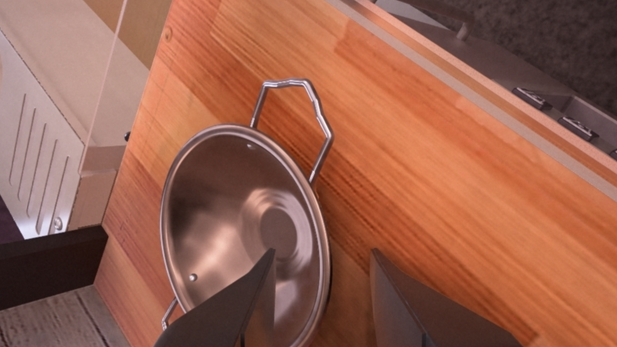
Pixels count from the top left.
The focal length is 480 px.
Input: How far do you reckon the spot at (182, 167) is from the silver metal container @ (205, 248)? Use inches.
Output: 1.7 inches
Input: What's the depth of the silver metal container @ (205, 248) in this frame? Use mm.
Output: 235 millimetres
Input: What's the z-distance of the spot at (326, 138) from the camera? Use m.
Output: 0.162 metres
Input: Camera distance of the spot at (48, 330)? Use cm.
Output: 30.6 centimetres
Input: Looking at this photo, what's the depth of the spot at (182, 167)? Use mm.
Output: 218 millimetres
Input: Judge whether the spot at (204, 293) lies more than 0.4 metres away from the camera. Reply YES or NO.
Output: NO
